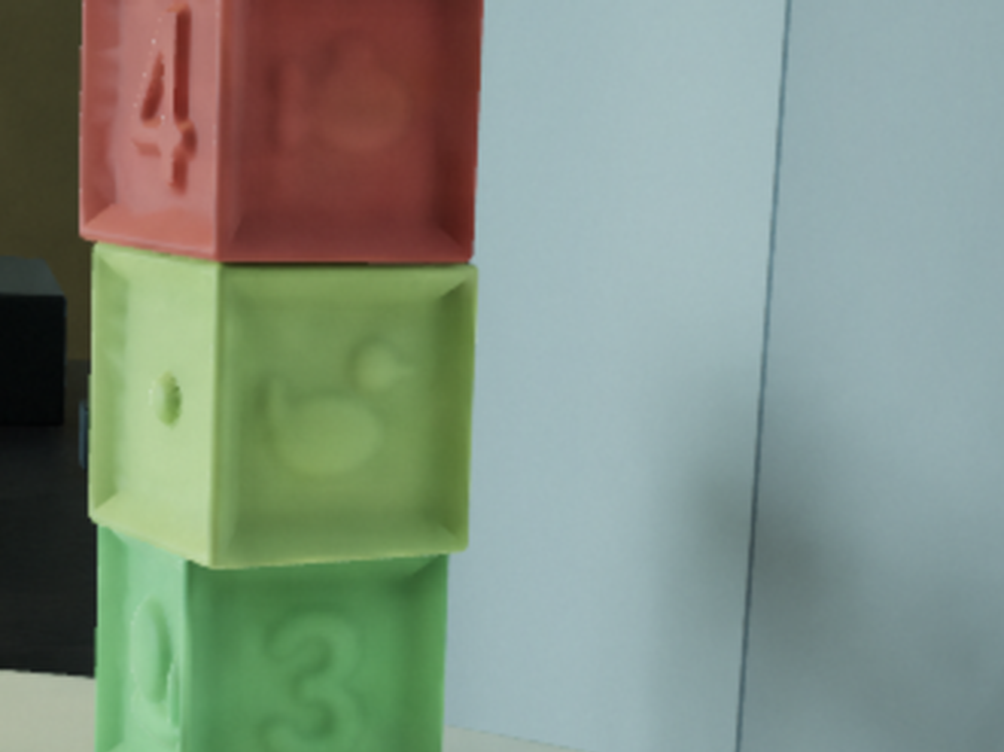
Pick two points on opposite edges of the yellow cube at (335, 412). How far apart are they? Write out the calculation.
Real span ≈ 7.4 cm
Endpoints: (91, 403), (470, 418)
Apparent span = √((470 - 91)² + (418 - 403)²) = 379 px
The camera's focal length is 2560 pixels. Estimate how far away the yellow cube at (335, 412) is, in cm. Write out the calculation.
Depth = focal length · real span / apparent span = 2560 · 7.4 / 379 = 50.0 cm
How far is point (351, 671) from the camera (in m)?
0.487
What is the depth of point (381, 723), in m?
0.493
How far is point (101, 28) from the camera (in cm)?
46.8
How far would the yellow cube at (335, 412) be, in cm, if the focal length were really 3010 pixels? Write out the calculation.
Depth = focal length · real span / apparent span = 3010 · 7.4 / 379 = 58.8 cm
